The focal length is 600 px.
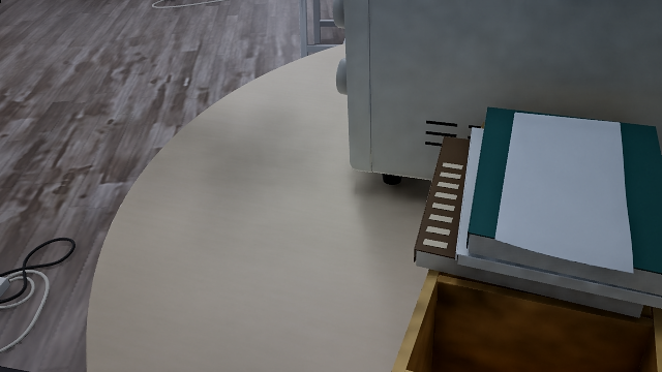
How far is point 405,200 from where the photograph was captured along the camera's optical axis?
0.549 metres

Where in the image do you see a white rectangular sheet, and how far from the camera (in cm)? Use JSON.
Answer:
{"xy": [570, 180], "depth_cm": 33.8}

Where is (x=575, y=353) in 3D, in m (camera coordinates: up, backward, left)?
(-0.090, -0.321, -0.131)

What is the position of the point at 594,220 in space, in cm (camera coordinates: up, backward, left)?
(-1.7, -30.3, -13.2)

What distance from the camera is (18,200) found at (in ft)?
6.415

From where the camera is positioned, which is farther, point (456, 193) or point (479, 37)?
point (479, 37)

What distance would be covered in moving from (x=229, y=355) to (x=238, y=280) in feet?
0.248

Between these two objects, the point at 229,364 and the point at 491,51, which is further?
the point at 491,51

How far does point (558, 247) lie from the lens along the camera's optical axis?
0.952ft

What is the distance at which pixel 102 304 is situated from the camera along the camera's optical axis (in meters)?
0.455

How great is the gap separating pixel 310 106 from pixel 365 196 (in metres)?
0.205

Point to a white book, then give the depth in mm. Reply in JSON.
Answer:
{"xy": [571, 282], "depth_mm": 297}

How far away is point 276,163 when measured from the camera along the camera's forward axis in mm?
616

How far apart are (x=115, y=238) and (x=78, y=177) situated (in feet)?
5.524

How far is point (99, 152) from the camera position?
2.203m

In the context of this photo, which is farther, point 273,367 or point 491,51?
point 491,51

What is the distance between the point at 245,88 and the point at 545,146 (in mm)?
487

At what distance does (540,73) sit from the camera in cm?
44.8

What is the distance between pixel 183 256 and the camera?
1.633ft
